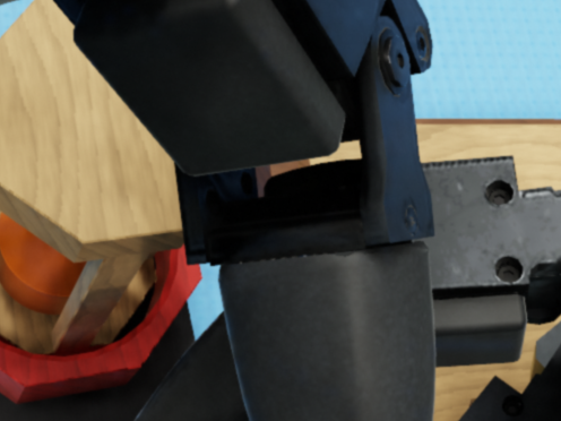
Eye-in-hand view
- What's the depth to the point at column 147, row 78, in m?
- 0.117 m
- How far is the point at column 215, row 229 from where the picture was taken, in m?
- 0.135 m
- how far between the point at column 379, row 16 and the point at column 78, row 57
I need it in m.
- 0.075 m
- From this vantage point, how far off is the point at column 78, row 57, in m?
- 0.193 m
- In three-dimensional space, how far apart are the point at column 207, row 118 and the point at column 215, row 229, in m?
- 0.019 m
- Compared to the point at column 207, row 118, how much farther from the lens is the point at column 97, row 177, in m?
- 0.067 m
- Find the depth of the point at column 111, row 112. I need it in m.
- 0.192 m
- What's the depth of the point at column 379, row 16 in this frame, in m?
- 0.133 m
